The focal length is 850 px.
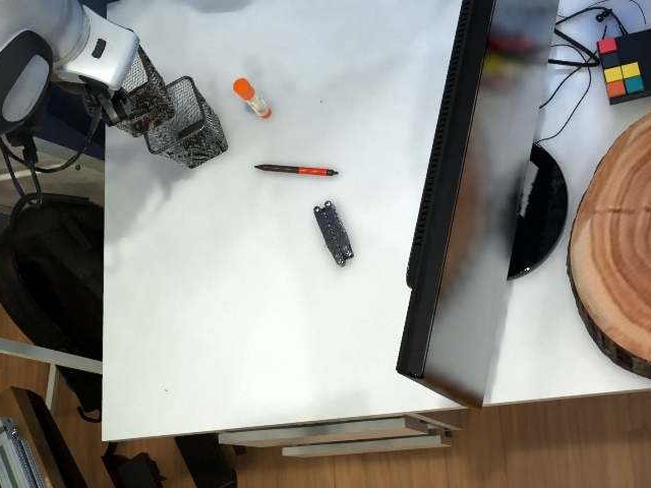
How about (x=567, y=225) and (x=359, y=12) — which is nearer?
(x=567, y=225)

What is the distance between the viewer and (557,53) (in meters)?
1.199

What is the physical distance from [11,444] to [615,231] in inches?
34.51

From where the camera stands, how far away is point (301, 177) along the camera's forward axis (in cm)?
127.4

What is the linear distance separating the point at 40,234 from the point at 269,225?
677 mm

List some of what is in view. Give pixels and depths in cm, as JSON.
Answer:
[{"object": "black monitor", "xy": [468, 260], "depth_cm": 81.4}, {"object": "mesh bin", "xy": [211, 136], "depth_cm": 131.5}, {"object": "mesh pen holder", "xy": [134, 126], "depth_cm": 117.5}]

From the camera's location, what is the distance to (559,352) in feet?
3.592

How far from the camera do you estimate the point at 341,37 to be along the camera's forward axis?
4.314 feet

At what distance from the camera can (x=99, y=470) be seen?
2.050m

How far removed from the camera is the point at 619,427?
1.718 m

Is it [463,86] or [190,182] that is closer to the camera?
[463,86]

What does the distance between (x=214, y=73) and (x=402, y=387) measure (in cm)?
59.0

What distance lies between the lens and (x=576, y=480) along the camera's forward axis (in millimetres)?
1718

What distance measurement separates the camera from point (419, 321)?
0.717 m

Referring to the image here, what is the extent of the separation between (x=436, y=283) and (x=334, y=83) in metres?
0.645

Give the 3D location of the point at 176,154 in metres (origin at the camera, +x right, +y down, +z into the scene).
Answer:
(-0.221, -0.134, 1.267)

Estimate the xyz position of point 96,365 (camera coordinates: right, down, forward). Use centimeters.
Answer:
(-39.3, 20.8, 146.4)

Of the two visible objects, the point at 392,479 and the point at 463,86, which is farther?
the point at 392,479
